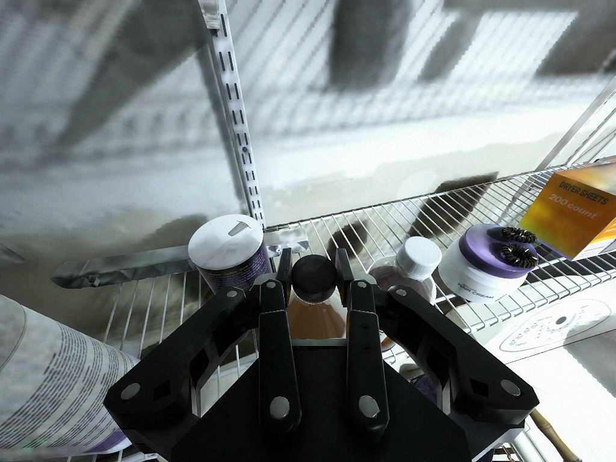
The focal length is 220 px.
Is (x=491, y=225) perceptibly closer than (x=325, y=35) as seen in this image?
No

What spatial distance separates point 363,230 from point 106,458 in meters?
1.577

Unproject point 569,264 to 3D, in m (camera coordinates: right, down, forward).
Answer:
(1.140, 0.148, 0.947)

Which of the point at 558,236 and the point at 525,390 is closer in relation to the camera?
the point at 525,390

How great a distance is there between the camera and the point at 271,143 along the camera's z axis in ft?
1.195

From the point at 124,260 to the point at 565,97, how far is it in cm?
97.5

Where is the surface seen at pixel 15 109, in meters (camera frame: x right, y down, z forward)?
(-0.332, -0.138, 0.247)

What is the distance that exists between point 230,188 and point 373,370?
0.387 meters

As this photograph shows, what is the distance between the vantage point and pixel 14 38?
8.42 inches

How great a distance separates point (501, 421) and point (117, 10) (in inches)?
16.11

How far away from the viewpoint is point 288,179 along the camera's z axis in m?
0.424

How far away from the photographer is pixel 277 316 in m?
0.090

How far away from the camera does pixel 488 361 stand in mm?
76

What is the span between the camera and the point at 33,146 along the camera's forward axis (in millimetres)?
274

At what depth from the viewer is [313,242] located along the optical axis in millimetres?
584

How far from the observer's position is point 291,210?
0.481 metres

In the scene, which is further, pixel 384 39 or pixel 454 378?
pixel 384 39

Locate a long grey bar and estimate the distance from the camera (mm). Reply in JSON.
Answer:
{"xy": [95, 268], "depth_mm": 350}

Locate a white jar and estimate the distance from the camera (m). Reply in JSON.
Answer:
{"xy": [461, 275], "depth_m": 0.331}
